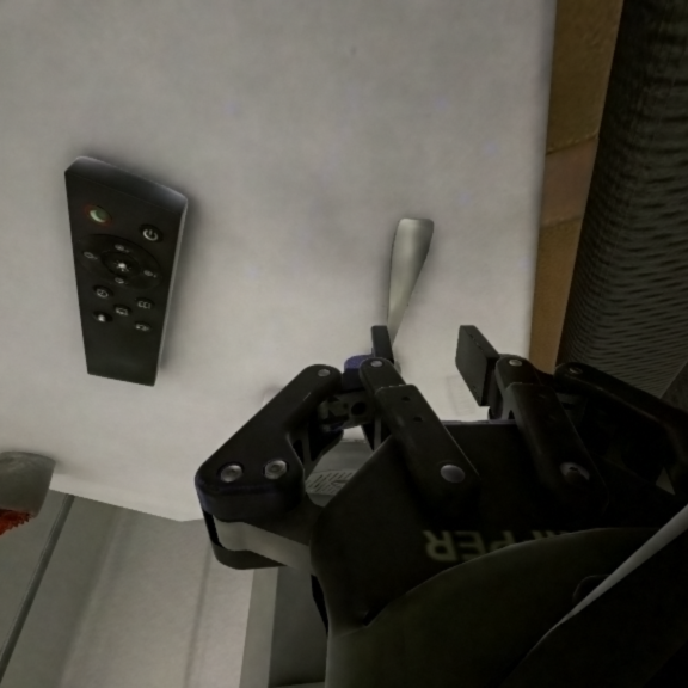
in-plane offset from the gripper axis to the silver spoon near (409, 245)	6 millimeters left, then 43 millimeters up.
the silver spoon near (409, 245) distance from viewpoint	170 millimeters.
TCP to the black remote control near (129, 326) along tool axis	26 millimeters.
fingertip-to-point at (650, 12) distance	204 millimeters.
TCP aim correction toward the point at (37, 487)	357 millimeters left, then 215 millimeters down.
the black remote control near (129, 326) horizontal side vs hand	Left.
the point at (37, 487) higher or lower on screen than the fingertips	Lower.
